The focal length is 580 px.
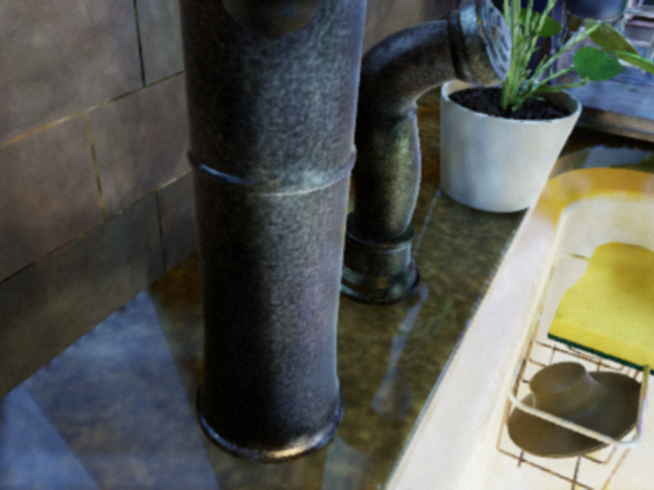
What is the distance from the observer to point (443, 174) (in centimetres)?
37.2

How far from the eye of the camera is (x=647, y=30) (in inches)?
28.98

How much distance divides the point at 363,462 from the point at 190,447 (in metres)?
0.062

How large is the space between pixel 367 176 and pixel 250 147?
117 millimetres

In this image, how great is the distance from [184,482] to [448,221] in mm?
218

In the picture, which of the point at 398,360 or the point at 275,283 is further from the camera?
the point at 398,360

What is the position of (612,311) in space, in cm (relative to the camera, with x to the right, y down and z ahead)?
(18.2, 4.2, 38.6)

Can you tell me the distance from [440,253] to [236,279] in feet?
0.581

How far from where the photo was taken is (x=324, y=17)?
13.0 centimetres

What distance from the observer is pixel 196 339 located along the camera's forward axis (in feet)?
0.831

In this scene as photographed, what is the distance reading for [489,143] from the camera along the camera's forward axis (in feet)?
1.083

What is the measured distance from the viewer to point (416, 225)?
0.345 meters

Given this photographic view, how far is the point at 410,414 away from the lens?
22.7cm

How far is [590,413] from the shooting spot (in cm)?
35.2

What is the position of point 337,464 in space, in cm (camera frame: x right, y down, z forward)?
(0.3, 7.7, 20.6)

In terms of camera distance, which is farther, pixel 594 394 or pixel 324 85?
pixel 594 394

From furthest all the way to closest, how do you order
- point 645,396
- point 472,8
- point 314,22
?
point 645,396
point 472,8
point 314,22
